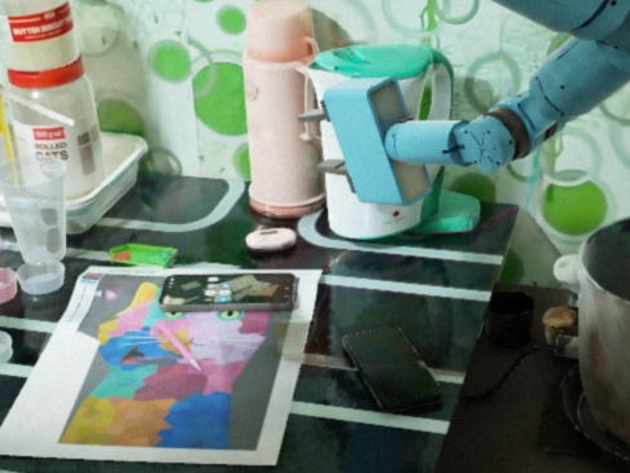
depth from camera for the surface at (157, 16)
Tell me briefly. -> The surface at (157, 16) sits about 1.82 metres away.
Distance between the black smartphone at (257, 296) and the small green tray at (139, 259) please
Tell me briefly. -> About 0.20 metres.
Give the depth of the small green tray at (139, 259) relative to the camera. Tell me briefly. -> The depth is 1.69 metres.
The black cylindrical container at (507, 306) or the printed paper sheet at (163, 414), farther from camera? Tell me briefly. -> The black cylindrical container is the more distant one.
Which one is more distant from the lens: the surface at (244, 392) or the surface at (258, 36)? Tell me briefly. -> It would be the surface at (258, 36).
